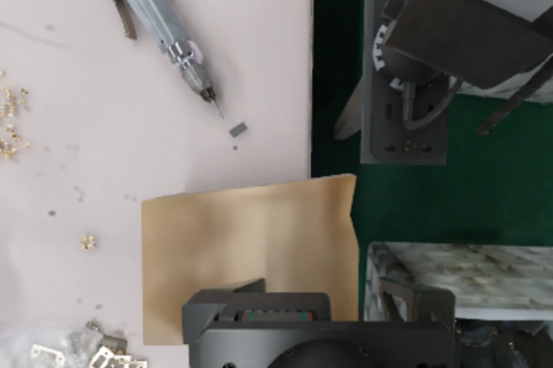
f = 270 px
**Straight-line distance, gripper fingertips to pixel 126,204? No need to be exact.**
Approximately 22 cm

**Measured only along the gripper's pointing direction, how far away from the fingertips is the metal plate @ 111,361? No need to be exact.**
Approximately 7 cm

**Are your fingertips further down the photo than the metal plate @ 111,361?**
No

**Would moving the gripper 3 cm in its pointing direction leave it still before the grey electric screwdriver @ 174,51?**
Yes

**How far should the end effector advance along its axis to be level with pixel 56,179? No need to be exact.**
Approximately 8 cm

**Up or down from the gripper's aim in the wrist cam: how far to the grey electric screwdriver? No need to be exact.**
19 cm up

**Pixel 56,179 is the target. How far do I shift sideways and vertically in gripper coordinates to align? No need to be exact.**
28 cm to the left / 7 cm up

